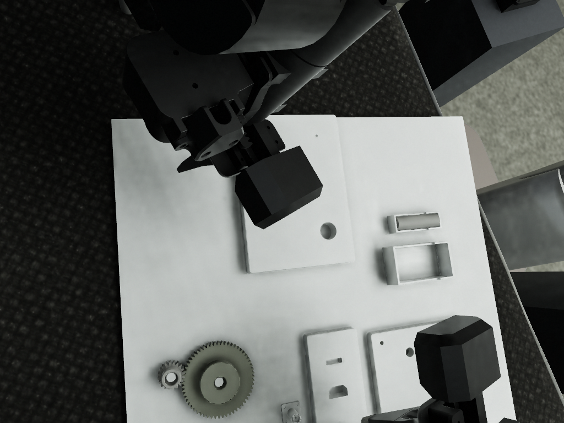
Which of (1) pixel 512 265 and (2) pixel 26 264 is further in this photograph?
(1) pixel 512 265

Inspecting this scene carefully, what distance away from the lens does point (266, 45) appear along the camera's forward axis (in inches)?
6.04

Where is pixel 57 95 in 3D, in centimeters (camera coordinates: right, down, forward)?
(-20.5, -10.6, 35.8)

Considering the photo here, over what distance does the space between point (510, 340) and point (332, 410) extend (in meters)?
0.227

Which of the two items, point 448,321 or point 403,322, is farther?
point 403,322

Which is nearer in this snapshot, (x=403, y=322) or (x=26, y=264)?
(x=26, y=264)

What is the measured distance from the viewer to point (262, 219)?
0.829ft

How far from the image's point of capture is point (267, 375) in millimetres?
359

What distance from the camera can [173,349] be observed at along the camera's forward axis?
0.343 meters

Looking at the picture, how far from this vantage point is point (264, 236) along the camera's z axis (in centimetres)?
36.5

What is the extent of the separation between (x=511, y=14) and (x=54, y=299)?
24.65 inches

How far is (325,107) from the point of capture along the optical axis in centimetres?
42.5

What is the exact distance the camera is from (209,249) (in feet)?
1.195

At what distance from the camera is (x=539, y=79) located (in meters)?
1.575

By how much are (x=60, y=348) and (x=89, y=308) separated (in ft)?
0.125

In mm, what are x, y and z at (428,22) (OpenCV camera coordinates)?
(216, -279, 579)

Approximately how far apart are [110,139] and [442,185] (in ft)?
1.143

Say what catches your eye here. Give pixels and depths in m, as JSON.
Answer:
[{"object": "long cylinder", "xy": [415, 223], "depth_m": 0.406}, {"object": "large grey gear", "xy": [238, 372], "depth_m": 0.344}, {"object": "small grey gear", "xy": [168, 368], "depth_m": 0.327}]
